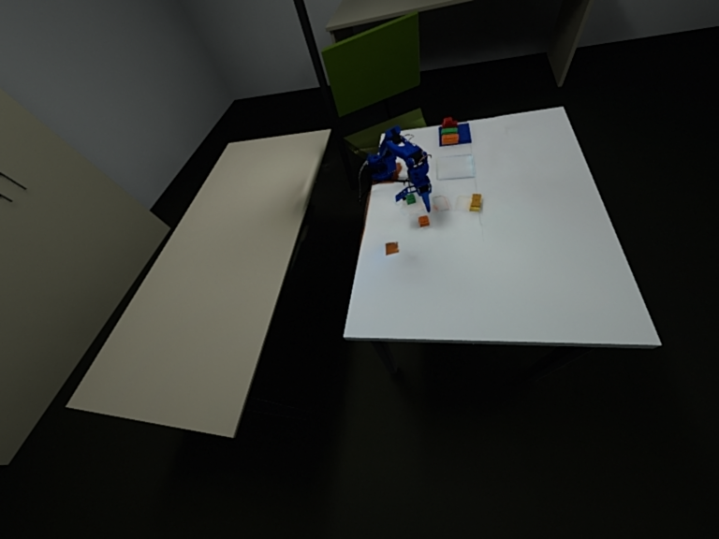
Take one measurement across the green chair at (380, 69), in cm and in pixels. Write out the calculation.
True size: about 55.8 cm
Edge pixels: (330, 84), (419, 59)
Apparent size = sqrt((419 - 330)^2 + (84 - 59)^2) = 92 px
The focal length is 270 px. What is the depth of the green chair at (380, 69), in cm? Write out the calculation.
Depth = focal length * true size / apparent size = 270 * 55.8 / 92 = 163.8 cm
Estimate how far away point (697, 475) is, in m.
0.983
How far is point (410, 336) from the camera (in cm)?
74.3
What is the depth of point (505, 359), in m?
1.317
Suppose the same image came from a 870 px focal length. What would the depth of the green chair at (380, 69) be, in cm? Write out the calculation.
Depth = focal length * true size / apparent size = 870 * 55.8 / 92 = 527.7 cm
